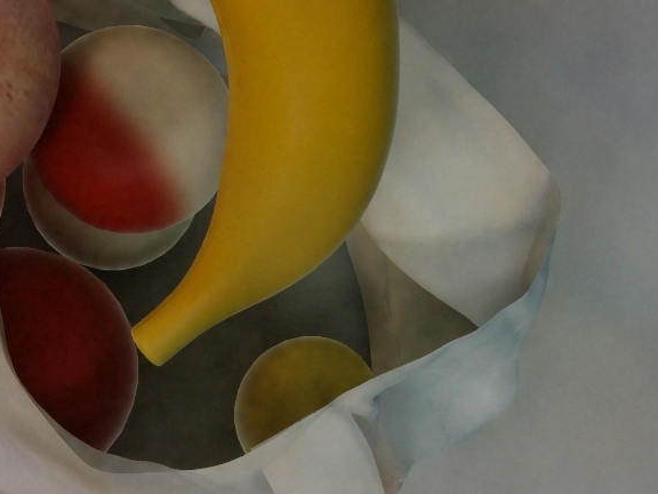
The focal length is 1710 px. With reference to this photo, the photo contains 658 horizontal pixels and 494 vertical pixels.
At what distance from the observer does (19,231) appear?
1.799ft

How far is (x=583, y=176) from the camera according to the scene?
583 millimetres

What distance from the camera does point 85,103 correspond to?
17.84 inches

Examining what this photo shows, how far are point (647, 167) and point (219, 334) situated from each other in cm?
15.9

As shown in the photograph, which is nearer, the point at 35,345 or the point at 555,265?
the point at 35,345

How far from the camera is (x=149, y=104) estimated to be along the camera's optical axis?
0.457 m

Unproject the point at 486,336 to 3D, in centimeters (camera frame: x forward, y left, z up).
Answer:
(43.3, -4.0, -2.3)

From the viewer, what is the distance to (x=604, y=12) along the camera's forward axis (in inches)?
23.67

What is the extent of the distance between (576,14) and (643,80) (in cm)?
3.3

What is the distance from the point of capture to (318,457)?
0.416 metres

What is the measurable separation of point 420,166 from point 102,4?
161mm

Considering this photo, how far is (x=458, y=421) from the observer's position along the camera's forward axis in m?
0.468

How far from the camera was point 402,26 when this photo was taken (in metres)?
0.449

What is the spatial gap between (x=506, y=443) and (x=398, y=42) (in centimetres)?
22.9

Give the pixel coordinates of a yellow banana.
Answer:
(328,176)

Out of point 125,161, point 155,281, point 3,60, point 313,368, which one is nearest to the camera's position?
point 3,60

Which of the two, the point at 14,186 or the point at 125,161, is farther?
the point at 14,186

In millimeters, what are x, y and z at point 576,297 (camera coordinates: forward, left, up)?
(571, -83, -17)
